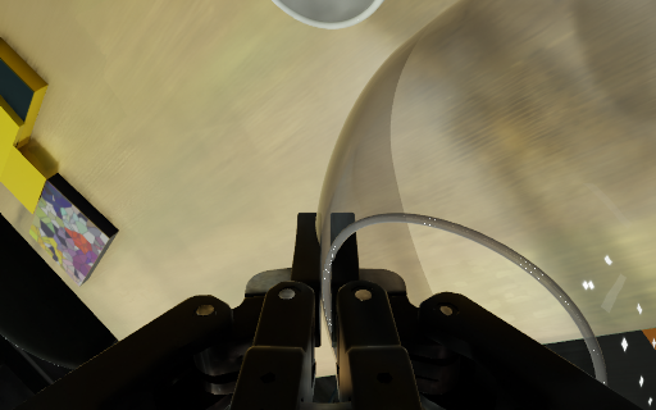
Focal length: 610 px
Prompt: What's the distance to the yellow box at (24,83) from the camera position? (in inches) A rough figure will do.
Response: Its depth is about 27 in.

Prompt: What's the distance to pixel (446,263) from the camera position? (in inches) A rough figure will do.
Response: Its depth is about 20 in.

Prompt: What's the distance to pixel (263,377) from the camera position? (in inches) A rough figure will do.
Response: Its depth is about 5 in.

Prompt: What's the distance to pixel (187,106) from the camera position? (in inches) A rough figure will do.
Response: Its depth is about 23 in.

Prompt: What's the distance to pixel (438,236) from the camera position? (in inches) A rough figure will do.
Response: Its depth is about 20 in.

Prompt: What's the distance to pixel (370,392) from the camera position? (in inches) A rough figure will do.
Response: Its depth is about 4 in.

